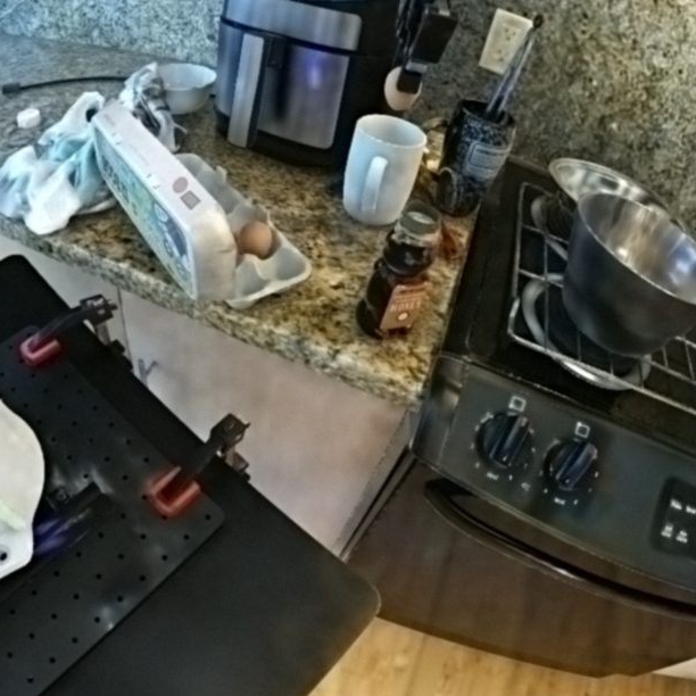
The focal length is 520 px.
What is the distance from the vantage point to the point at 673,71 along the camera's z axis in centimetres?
66.9

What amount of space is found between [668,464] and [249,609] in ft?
1.450

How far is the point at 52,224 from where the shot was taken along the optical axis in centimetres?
53.7

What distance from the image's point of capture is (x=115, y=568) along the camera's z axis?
0.358 metres

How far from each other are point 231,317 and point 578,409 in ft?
1.202

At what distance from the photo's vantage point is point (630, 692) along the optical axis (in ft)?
3.532

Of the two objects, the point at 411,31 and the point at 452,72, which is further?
the point at 452,72

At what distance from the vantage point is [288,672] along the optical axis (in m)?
0.347

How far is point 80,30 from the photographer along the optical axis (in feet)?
3.119

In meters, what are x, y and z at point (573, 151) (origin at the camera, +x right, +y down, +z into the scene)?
(0.415, -0.354, 0.842)

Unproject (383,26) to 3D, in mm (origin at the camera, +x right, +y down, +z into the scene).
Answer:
(47, -393, 553)

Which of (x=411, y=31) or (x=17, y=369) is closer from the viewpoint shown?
(x=411, y=31)

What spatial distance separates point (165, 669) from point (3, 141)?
773mm

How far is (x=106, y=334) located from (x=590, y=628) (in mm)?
879

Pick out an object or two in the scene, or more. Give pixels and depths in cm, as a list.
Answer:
- deep pot [647, 270]: 57.4 cm
- egg carton [192, 192]: 41.0 cm
- white mug [379, 142]: 56.6 cm

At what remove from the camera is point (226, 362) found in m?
0.622

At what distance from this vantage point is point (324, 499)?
30.96 inches

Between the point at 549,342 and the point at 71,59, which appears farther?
the point at 71,59
